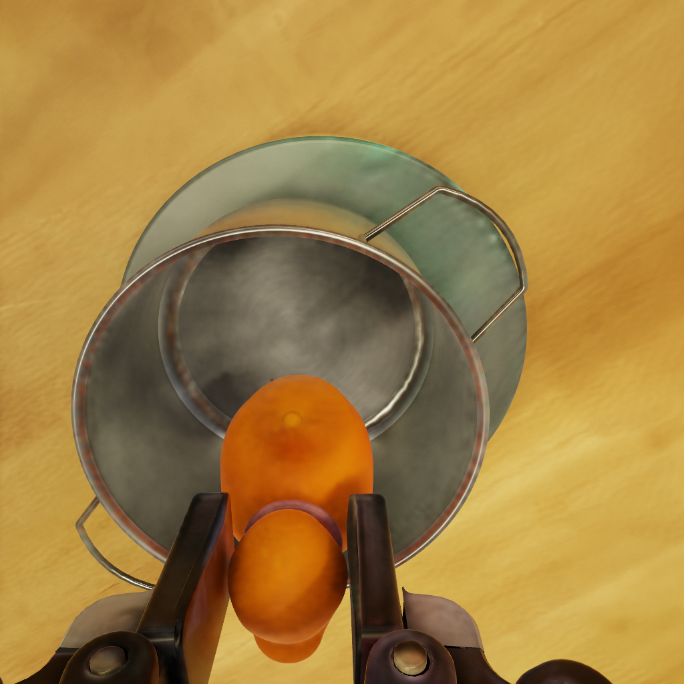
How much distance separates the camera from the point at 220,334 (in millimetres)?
193

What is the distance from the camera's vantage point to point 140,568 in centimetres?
28.9

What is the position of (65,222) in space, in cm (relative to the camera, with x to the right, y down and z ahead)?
(-10.9, -4.7, 22.8)

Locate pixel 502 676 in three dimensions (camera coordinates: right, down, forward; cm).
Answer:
(8.9, 18.5, 32.0)

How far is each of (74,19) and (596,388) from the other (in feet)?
0.828

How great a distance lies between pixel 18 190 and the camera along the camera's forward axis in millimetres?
223

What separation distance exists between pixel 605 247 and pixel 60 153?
21.6cm

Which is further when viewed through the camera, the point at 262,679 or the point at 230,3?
the point at 262,679

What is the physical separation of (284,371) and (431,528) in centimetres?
7.8

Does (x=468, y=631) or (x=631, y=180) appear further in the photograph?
(x=631, y=180)

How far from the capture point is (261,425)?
0.404 ft

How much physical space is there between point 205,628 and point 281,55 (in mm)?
187

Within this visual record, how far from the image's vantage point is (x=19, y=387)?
253mm

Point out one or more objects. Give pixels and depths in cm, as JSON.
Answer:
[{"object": "orange toy", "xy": [316, 441], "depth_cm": 12.3}, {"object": "silver pot", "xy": [182, 358], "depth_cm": 19.6}]

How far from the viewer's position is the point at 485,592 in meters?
0.299

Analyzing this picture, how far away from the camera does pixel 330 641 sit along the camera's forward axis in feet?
1.014

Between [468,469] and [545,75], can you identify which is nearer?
[468,469]

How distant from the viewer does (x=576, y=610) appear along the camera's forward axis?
0.998ft
